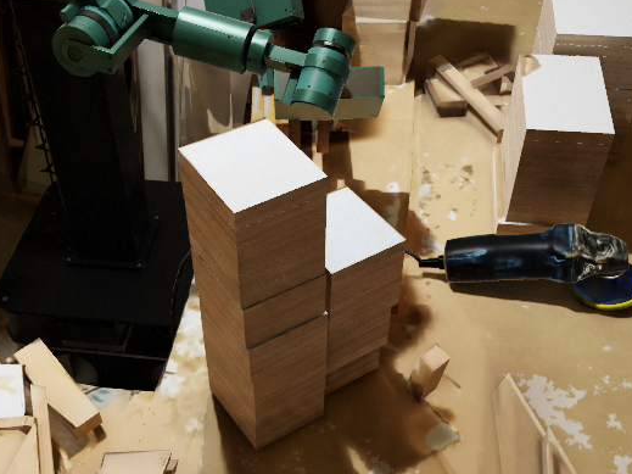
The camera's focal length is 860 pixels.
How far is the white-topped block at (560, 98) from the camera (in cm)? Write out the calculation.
True span ~ 12.1 cm
Edge pixels: (520, 97), (607, 101)
Span in the image = sqrt((607 - 520)**2 + (101 - 97)**2) = 87 px
Distance from the camera = focal length * true span / span in the image = 860 * 12.1 / 87 = 119.6 cm
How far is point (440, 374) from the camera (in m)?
1.147
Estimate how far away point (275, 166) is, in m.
0.853
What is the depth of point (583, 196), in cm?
127.2
